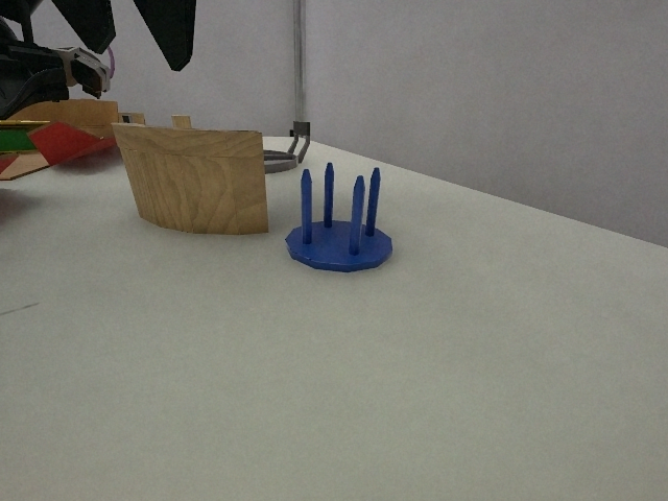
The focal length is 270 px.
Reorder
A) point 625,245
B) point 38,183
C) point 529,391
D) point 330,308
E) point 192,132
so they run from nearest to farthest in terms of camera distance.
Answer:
point 529,391 < point 330,308 < point 192,132 < point 625,245 < point 38,183

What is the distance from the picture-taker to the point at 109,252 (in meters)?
0.121

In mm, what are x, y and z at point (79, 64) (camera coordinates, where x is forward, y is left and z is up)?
(407, 386, 283)

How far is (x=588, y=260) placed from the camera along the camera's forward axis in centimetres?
13.3

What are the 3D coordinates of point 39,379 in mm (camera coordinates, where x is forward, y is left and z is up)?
(63, 70, -30)

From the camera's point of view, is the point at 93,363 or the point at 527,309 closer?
the point at 93,363

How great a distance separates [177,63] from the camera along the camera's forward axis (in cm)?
12.7

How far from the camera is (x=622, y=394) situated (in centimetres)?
6.6

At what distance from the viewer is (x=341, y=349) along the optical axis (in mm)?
75

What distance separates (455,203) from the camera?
0.723 ft

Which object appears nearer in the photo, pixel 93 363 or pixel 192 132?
pixel 93 363

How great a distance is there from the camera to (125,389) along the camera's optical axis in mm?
62

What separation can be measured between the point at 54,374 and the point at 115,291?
35mm

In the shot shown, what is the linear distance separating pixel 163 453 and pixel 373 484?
0.039 m

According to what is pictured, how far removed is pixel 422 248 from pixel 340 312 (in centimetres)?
6.8

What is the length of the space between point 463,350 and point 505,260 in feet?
0.242

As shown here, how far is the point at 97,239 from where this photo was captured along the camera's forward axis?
0.432ft

